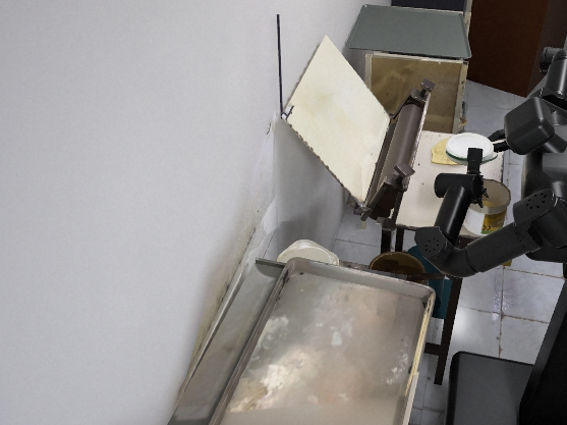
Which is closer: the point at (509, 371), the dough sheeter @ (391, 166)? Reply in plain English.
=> The closer one is the dough sheeter @ (391, 166).
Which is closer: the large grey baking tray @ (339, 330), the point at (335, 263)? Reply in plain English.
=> The closer one is the large grey baking tray @ (339, 330).
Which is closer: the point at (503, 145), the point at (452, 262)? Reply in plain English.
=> The closer one is the point at (452, 262).
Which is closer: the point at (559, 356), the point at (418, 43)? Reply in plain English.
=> The closer one is the point at (559, 356).
